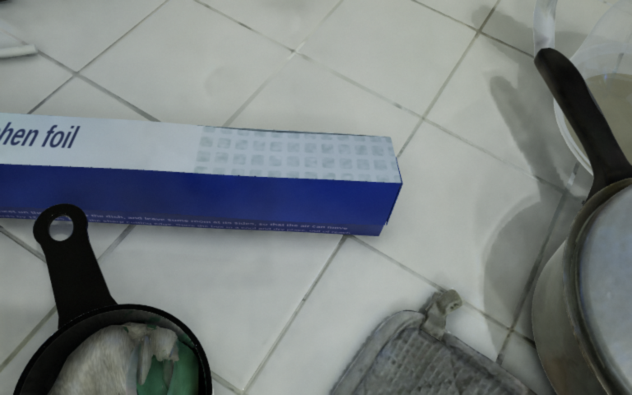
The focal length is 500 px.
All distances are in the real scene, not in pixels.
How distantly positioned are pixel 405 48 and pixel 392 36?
1.6cm

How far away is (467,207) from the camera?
0.333 meters

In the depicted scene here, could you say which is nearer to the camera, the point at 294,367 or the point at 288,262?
the point at 294,367

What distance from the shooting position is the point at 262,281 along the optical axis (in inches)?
11.59

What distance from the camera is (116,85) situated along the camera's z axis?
0.356 metres

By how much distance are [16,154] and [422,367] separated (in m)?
0.239

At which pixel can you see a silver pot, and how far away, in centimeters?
(549, 332), 27.0 centimeters

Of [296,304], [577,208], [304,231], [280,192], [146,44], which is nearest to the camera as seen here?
[280,192]

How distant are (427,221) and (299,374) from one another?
12.6 centimetres

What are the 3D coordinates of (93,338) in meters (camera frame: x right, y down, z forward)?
(-0.098, 0.062, 0.222)

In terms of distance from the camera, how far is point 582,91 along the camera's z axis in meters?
0.323

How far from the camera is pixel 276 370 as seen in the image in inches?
10.65

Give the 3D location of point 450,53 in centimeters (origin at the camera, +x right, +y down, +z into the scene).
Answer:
(10.8, -11.5, 40.5)

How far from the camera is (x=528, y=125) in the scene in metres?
0.375

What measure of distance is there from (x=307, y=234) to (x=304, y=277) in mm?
28

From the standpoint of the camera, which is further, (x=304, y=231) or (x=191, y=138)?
(x=304, y=231)

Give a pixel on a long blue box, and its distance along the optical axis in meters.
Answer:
(102, 153), 0.264 meters

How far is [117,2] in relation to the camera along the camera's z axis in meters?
0.397

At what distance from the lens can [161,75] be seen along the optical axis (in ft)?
1.197
